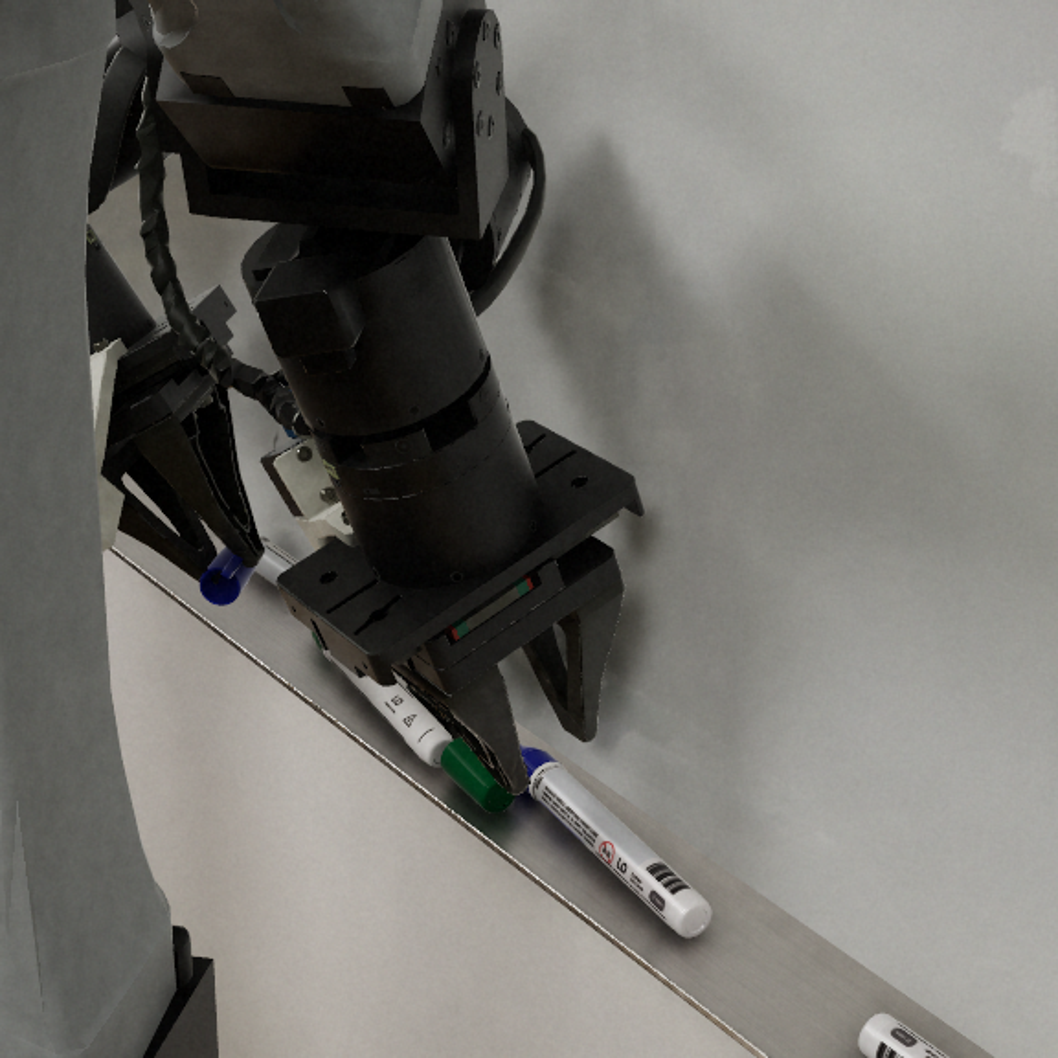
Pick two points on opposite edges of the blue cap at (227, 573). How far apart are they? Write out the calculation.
Real size ≈ 2.2 cm
Opposite edges: (209, 600), (240, 557)
Size in pixels = sqrt((240 - 209)^2 + (600 - 557)^2) = 53 px
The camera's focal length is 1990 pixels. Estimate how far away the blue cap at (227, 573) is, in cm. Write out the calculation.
Distance from the camera = focal length * real size / size in pixels = 1990 * 2.2 / 53 = 82.6 cm
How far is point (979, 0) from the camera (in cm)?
50.9
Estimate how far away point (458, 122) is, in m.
0.50
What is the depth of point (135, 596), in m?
1.11
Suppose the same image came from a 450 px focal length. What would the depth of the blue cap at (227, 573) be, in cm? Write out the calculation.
Distance from the camera = focal length * real size / size in pixels = 450 * 2.2 / 53 = 18.7 cm
